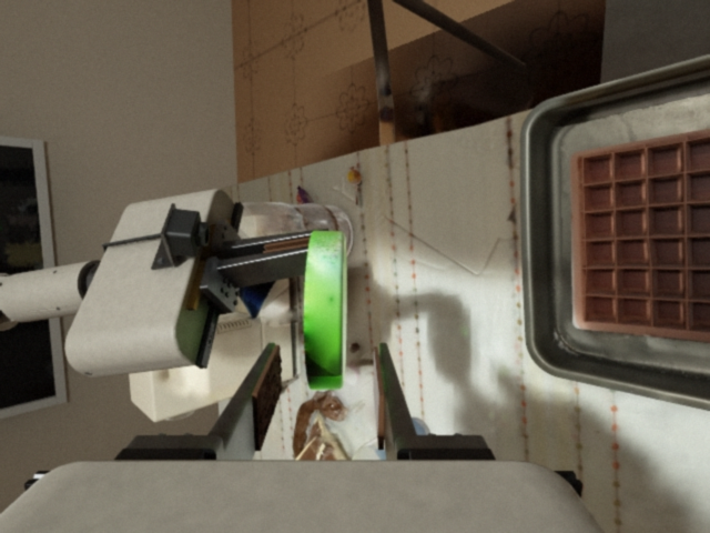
Q1. Looking at this photo, would you say the brown plastic bag at x=323, y=404 is nearer to the camera than the spot at pixel x=173, y=271?
A1. no

Q2. The spot at pixel x=305, y=506 is how far from the spot at pixel x=113, y=345?
A2. 0.226 m

Q3. Give me the range from the camera to the spot at pixel x=113, y=345.
A3. 0.261 m

Q4. From this vantage point, how far off is the green jar lid at x=328, y=375?
A4. 0.223 m

Q5. need distance the green jar lid at x=328, y=375 to the brown plastic bag at x=323, y=404
A5. 0.583 m

Q6. Depth estimate for the spot at pixel x=308, y=338, please.
A6. 0.211 m

